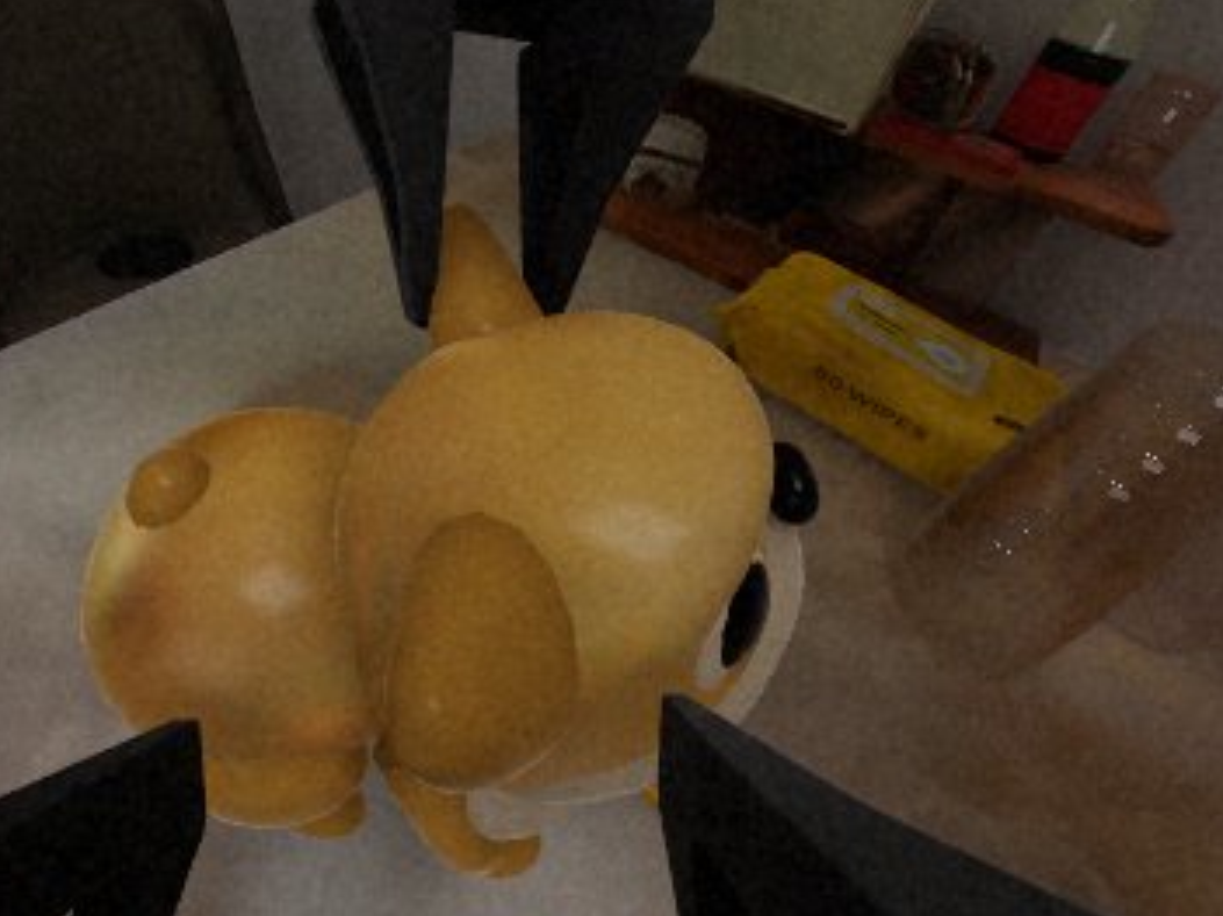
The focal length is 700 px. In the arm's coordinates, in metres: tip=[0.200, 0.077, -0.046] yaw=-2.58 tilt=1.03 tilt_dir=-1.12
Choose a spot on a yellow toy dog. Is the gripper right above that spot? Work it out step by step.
Yellow toy dog: at (493, 653)
Spot straight below the gripper: (425, 777)
Gap right in the image ≈ 0.006 m
Gap up in the image ≈ 0.010 m
Image right, in the arm's axes = (cos(yaw), sin(yaw)) = (cos(-2.58), sin(-2.58)) = (-0.846, -0.533)
Image up, in the arm's axes = (-sin(yaw), cos(yaw)) = (0.533, -0.846)
Move = gap right * image right + gap up * image up = 0.006 * (-0.846, -0.533) + 0.010 * (0.533, -0.846) = (0.000, -0.012) m
New position = tip + move = (0.200, 0.077) + (0.000, -0.012) = (0.200, 0.065) m
Length of the move = sqrt(0.000^2 + (-0.012)^2) = 0.012 m
Lined up (within 0.02 m)? 0.012 < 0.02, so yes
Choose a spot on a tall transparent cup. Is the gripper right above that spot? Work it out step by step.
Tall transparent cup: at (1203, 433)
Spot straight below the gripper: (425, 777)
Gap right in the image ≈ 0.271 m
Gap up in the image ≈ 0.140 m
Image right, in the arm's axes = (cos(yaw), sin(yaw)) = (cos(-2.58), sin(-2.58)) = (-0.846, -0.533)
Image up, in the arm's axes = (-sin(yaw), cos(yaw)) = (0.533, -0.846)
Move = gap right * image right + gap up * image up = 0.271 * (-0.846, -0.533) + 0.140 * (0.533, -0.846) = (-0.155, -0.263) m
New position = tip + move = (0.200, 0.077) + (-0.155, -0.263) = (0.045, -0.186) m
Length of the move = sqrt((-0.155)^2 + (-0.263)^2) = 0.305 m
Lined up (within 0.02 m)? 0.305 >= 0.02, so no
